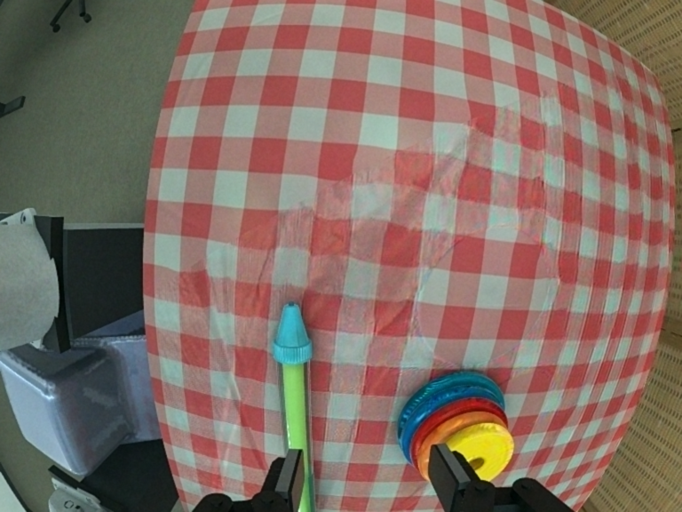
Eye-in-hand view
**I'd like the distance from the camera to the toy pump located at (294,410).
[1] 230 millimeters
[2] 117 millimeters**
[1]

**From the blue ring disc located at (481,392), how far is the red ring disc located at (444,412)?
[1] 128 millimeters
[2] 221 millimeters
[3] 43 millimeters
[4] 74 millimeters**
[3]

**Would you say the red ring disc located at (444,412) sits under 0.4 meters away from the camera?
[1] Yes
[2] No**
[1]

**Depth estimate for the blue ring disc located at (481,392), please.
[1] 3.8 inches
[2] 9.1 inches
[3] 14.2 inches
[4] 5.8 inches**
[2]

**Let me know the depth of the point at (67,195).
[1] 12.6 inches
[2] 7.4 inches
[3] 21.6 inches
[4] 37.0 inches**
[4]

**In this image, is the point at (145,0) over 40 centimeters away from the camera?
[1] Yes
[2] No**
[1]

